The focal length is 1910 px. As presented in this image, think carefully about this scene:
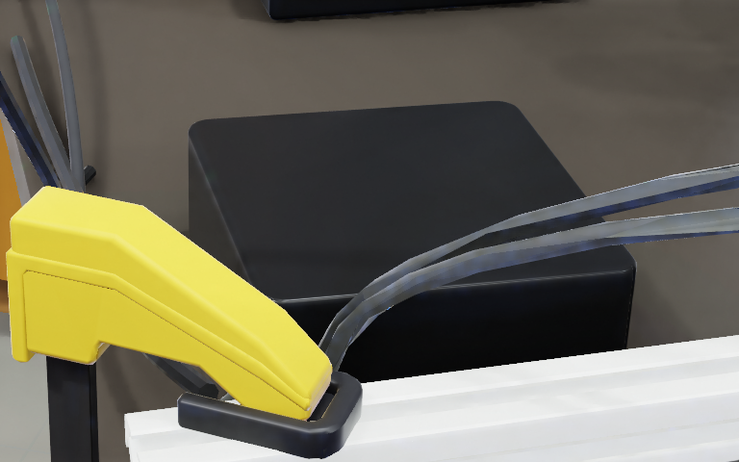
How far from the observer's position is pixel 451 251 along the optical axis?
47.6 cm

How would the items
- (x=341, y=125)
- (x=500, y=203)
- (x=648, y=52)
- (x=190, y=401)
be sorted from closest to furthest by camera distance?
1. (x=190, y=401)
2. (x=500, y=203)
3. (x=341, y=125)
4. (x=648, y=52)

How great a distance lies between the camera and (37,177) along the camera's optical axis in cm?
66.5

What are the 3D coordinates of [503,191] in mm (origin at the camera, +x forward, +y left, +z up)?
(584, -41, 12)

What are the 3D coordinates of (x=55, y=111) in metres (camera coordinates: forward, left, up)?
(0.711, 0.117, 0.045)

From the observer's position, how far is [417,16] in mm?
803

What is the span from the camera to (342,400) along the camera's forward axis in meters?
0.46

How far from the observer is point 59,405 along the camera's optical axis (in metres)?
0.48

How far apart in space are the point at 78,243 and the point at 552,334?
0.16 metres

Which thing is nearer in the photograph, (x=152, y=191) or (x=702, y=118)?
(x=152, y=191)

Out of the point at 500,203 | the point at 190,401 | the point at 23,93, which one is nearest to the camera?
the point at 190,401

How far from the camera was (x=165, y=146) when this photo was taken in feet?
2.26

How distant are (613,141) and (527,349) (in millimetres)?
178

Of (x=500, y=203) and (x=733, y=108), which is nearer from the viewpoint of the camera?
(x=500, y=203)

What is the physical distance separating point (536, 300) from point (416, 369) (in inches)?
1.55

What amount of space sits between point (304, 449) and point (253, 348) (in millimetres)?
27

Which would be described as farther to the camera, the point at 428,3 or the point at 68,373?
the point at 428,3

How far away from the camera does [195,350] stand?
17.73 inches

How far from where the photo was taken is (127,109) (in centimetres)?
71.5

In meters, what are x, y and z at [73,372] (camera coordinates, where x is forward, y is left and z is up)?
(0.477, 0.074, -0.035)

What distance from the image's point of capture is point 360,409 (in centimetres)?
46.2

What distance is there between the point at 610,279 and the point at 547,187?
53 mm

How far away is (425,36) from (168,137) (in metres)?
0.14
